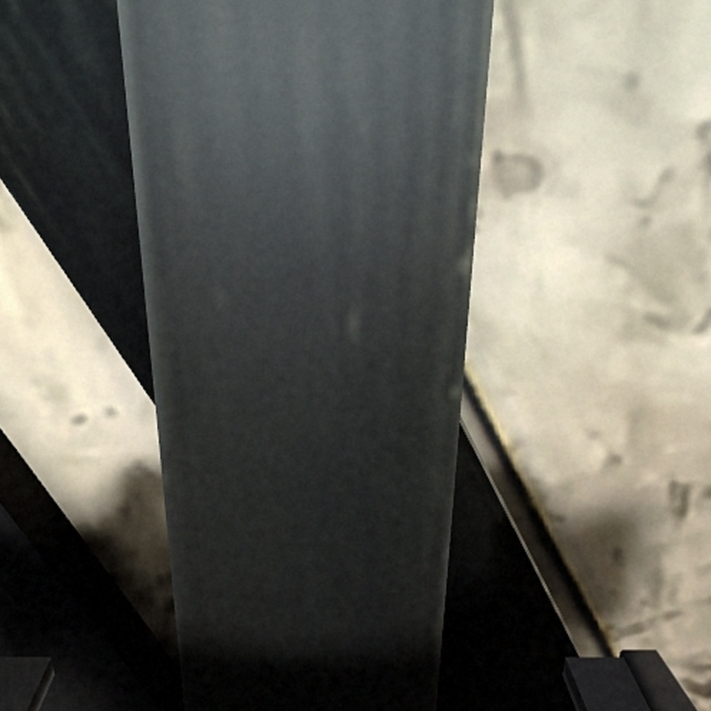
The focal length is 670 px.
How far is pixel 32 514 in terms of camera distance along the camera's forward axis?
6.08 inches

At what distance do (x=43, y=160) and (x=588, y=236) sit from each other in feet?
0.36

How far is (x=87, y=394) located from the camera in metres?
0.15

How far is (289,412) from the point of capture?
0.347ft

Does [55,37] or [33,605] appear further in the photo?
[33,605]

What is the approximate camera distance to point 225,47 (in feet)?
0.28

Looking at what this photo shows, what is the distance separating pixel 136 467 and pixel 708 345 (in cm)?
13.7

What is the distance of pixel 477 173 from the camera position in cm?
9.3

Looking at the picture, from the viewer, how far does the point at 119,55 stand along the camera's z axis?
98 millimetres

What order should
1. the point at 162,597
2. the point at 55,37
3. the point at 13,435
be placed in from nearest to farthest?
the point at 55,37 → the point at 13,435 → the point at 162,597

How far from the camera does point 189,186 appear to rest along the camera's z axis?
9.1 centimetres

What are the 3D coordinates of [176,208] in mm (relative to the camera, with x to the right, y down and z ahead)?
(-25, -21, 92)

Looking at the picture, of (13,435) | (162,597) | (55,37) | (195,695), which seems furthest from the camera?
(162,597)

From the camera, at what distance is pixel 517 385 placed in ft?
0.52

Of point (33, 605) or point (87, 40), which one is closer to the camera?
point (87, 40)

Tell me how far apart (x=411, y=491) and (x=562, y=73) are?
87 millimetres

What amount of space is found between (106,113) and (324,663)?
0.10 metres

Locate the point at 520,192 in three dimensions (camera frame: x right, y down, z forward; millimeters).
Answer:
(35, -35, 141)

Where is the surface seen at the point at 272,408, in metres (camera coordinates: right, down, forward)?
(-0.013, 0.008, 0.105)

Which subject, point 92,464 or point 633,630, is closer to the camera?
point 92,464

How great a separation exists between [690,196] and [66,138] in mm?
123

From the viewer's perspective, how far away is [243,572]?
0.386 feet

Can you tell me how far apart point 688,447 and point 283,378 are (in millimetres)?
114
